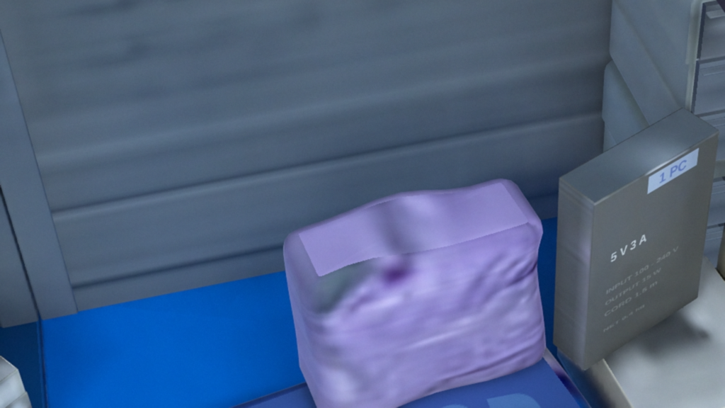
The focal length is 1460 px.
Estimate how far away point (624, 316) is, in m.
1.189
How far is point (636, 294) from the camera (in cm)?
118.0
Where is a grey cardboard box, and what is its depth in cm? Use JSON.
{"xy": [609, 269], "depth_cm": 113.4}
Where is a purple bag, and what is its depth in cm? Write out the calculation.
Pixel: (427, 278)
Opposite edges: (293, 315), (538, 279)
Apparent size = √((538 − 293)² + (315 − 279)²) = 248 px
Real size ≈ 19.4 cm
Depth = focal length × real size / apparent size = 1460 × 19.4 / 248 = 114.2 cm
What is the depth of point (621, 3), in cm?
127.5
